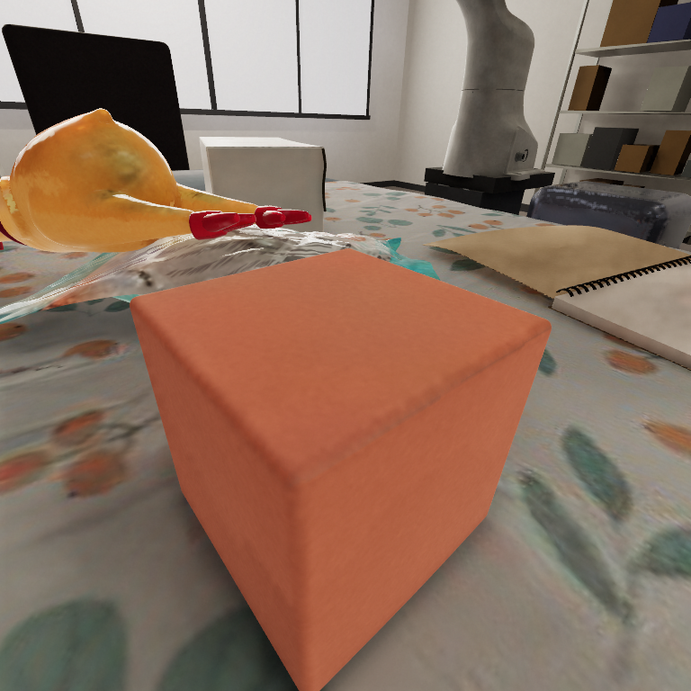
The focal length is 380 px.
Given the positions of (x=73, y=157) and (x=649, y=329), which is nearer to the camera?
(x=73, y=157)

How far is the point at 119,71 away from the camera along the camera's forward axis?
1.208 m

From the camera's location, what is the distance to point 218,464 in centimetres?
7.3

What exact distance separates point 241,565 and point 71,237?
195 millimetres

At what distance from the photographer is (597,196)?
604 millimetres

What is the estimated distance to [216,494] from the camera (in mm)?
83

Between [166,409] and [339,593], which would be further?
[166,409]

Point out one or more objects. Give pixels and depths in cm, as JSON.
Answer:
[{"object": "orange cube block", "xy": [346, 453], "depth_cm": 5.2}, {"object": "yellow rubber chicken", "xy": [95, 205], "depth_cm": 18.7}, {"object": "spiral notebook", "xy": [651, 309], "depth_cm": 24.2}]

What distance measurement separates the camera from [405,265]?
0.215 m

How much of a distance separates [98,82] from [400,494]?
160.3 centimetres

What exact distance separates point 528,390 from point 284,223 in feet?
0.556

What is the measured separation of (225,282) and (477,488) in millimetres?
85

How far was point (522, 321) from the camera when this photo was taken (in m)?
0.086

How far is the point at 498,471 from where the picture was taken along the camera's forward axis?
0.107 metres

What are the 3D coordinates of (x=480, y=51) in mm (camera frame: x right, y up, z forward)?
(228, 495, 648)

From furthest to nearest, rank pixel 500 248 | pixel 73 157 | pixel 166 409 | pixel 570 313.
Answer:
pixel 500 248, pixel 570 313, pixel 73 157, pixel 166 409

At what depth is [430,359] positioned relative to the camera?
0.233 ft

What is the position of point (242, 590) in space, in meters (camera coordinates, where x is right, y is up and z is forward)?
(-0.026, -0.061, 0.096)
